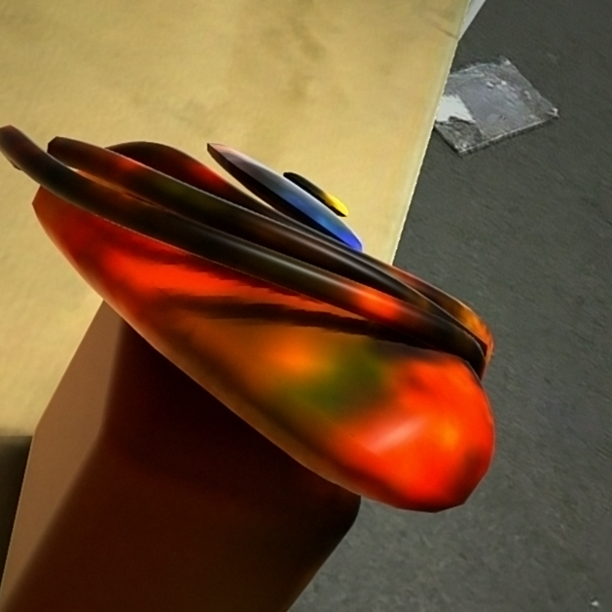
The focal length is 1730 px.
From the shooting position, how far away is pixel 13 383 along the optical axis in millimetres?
442

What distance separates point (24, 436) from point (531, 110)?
202.0 centimetres

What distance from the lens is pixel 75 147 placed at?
34.2 cm

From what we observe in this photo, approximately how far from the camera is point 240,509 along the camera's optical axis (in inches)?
13.39

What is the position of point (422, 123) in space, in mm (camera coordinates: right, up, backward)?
(40, 63, -601)

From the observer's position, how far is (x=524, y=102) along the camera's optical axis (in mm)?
2399

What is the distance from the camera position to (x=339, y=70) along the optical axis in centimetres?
60.0

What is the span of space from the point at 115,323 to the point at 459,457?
3.66 inches

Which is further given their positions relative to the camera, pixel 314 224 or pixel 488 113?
pixel 488 113

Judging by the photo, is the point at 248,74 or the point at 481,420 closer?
the point at 481,420

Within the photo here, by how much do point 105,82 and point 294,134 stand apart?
0.213 ft

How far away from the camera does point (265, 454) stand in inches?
13.42

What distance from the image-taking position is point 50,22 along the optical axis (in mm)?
548

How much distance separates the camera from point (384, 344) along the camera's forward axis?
12.43 inches

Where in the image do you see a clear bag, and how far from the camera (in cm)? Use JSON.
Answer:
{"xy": [477, 97], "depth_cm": 235.5}

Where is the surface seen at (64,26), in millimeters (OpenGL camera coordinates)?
(-76, 88, -550)

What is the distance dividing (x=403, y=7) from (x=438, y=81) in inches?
1.57

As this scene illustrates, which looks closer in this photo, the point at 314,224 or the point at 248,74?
the point at 314,224
